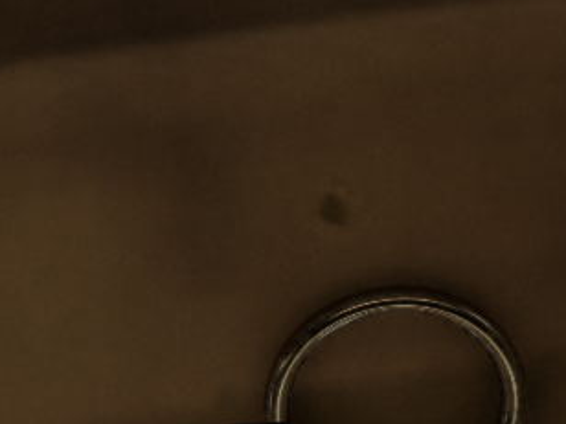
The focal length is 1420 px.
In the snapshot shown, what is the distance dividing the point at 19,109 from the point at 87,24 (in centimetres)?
1.4

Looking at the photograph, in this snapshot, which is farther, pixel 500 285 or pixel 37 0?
pixel 500 285

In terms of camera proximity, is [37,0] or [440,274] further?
[440,274]

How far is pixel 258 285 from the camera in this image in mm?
189

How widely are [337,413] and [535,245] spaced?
3.6 cm

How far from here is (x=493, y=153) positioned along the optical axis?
0.182 m

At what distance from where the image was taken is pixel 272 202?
184mm

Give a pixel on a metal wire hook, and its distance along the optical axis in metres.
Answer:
[484, 323], 0.189 metres

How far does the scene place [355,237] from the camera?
187 mm

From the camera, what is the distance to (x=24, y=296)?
0.188 meters

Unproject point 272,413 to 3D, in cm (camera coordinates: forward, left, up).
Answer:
(19.3, 0.1, -2.7)

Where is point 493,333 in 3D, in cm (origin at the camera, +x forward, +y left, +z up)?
(19.0, -2.8, -1.6)

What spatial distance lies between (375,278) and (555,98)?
0.033m

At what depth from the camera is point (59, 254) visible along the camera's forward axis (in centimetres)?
18.5

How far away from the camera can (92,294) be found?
188 millimetres

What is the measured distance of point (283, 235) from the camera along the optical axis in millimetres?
186

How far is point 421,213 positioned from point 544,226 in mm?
16
